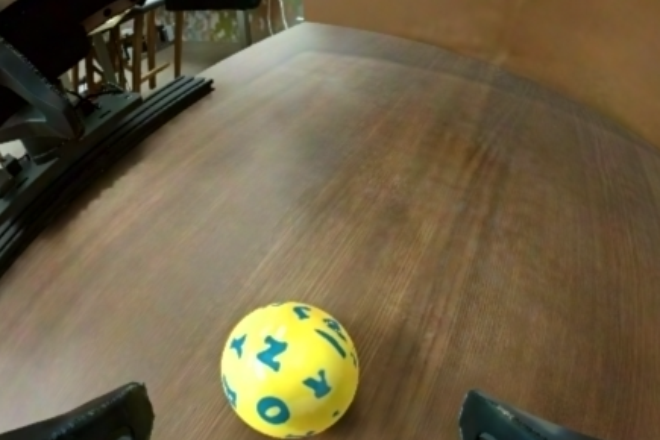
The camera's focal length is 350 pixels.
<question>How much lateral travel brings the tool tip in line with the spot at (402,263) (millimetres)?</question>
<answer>65 mm right.</answer>
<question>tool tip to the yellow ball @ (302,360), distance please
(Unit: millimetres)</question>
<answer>39 mm.</answer>
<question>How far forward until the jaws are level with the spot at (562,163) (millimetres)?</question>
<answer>259 mm.</answer>
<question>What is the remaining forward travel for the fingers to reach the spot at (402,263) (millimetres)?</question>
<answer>146 mm.</answer>
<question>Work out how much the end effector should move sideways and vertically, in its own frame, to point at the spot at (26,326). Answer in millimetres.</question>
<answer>219 mm left, 45 mm down.</answer>
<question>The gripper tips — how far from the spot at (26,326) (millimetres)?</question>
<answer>246 mm.</answer>
